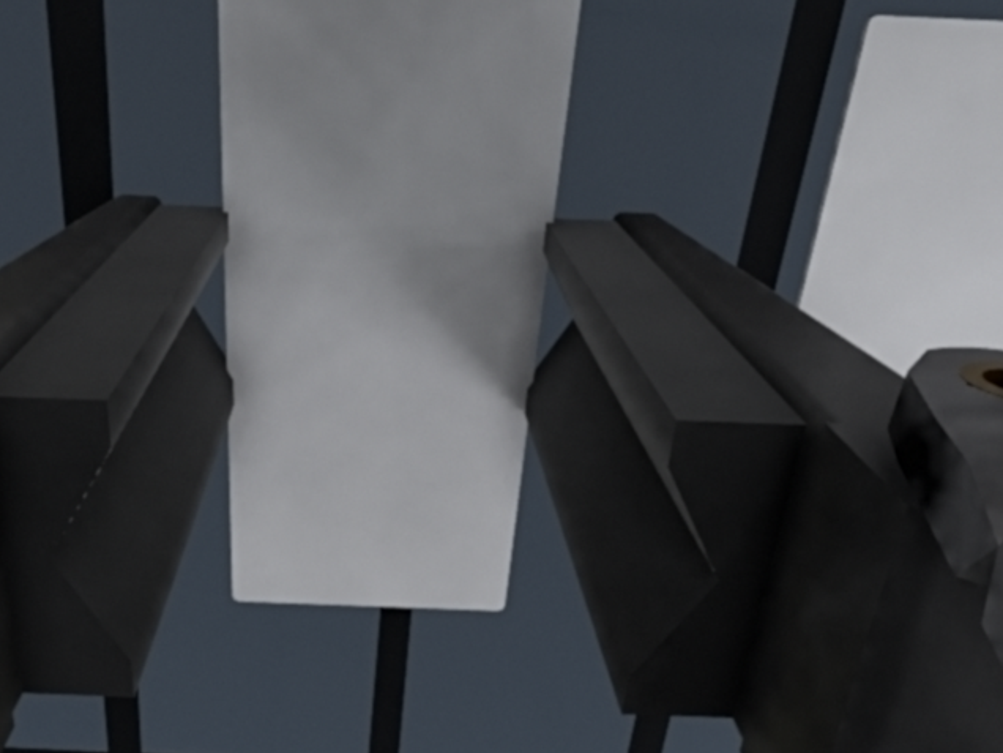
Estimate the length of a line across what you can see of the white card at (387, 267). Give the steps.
Physical size ≈ 3.4 cm
Opposite edges: (225, 260), (545, 274)
Apparent size = √((545 - 225)² + (274 - 260)²) = 320 px
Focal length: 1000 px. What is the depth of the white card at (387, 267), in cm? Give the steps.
Depth = focal length × physical size / apparent size = 1000 × 3.4 / 320 = 10.6 cm
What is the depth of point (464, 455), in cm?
11.6
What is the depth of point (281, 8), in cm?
9.4
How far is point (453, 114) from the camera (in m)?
0.099
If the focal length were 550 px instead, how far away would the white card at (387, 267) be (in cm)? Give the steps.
Depth = focal length × physical size / apparent size = 550 × 3.4 / 320 = 5.8 cm
